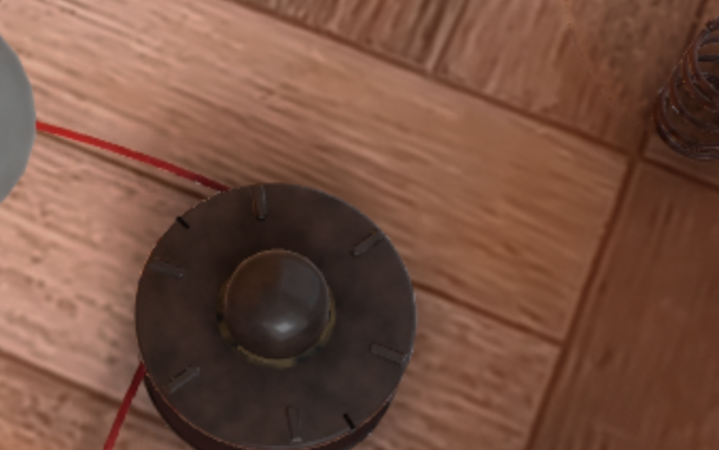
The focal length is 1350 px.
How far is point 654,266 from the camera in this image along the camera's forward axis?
30.3cm

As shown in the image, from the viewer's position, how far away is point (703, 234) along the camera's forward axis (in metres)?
0.307

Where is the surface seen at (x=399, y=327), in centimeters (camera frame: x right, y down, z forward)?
(0.8, 2.0, 26.6)

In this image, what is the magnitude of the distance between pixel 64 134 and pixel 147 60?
0.033 metres

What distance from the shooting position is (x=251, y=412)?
25.6cm

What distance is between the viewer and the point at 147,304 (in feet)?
0.862

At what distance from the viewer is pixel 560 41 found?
0.323 metres

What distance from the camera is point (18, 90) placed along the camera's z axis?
13.2 centimetres

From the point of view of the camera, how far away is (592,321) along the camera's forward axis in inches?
11.67

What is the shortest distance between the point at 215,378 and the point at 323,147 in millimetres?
70

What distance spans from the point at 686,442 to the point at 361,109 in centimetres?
10.2

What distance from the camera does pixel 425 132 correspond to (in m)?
0.310

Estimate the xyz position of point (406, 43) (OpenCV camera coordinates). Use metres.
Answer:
(0.011, -0.042, 0.319)
